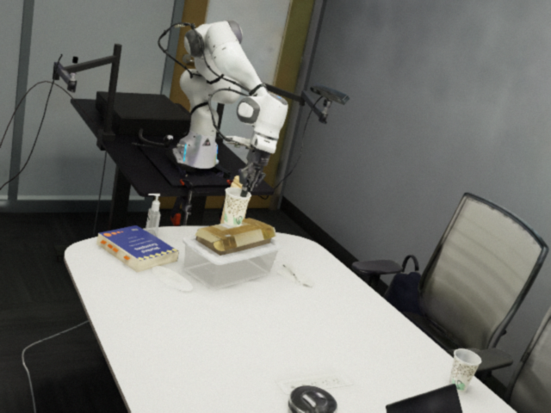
Determine the distance from the plastic storage box near column 192, row 264 to the paper cup near column 238, row 209. Answer: ~0.29m
What depth would a depth sensor at the camera report for the brown cardboard box near column 218, row 237? Answer: ~2.64m
How much distance separates the camera from the plastic storage box near column 192, row 264? Answer: ~2.71m
Quick one: depth of the paper cup near column 238, row 209? Answer: ~2.57m
